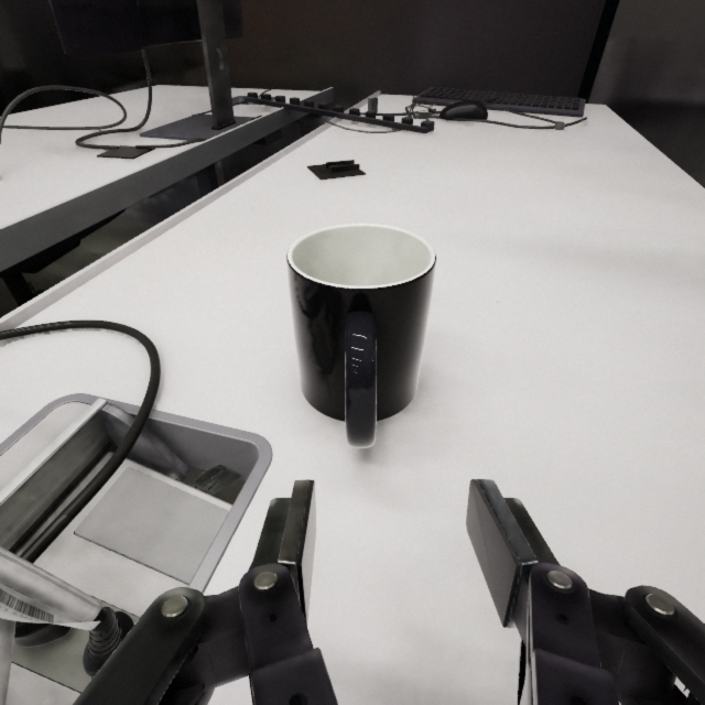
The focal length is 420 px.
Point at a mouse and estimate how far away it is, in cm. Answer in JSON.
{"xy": [469, 110], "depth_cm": 99.3}
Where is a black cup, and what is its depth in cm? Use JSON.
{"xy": [362, 280], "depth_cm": 28.5}
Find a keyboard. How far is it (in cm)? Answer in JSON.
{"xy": [543, 101], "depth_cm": 113.1}
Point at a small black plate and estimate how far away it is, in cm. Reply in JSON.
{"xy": [331, 172], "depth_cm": 66.9}
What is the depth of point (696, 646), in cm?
8.0
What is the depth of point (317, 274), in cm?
26.9
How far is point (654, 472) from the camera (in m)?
0.234
